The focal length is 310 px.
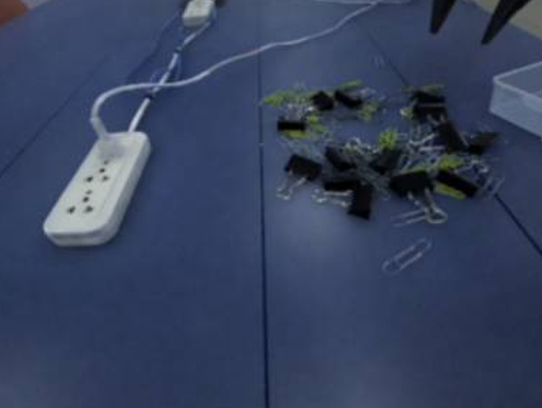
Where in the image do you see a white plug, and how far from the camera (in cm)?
[106, 151], 30.2 cm

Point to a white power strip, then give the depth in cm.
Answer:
(97, 185), 27.9 cm

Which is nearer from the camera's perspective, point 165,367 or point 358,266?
point 165,367

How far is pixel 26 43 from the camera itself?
0.65 meters

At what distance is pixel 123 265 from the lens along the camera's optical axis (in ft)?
0.80

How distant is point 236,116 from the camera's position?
392 millimetres

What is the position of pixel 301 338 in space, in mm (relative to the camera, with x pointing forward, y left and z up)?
(209, -17, -84)

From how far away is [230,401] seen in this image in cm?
18.6

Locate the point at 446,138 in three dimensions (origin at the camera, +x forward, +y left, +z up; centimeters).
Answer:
(32.5, -17.2, 6.8)

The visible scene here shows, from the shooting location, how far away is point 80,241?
25.0 cm

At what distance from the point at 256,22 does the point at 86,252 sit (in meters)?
0.61

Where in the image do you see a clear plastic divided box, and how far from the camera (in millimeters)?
[541, 115], 327 millimeters

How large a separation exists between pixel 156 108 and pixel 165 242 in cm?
24.0

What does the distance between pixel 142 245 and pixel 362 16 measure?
2.121ft

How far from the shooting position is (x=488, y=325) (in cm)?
21.5

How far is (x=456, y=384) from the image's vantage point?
0.19m

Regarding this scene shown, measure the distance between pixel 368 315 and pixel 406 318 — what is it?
2.4 centimetres

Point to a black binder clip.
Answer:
[456, 139]

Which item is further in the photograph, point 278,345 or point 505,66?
point 505,66

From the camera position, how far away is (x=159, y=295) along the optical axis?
228mm
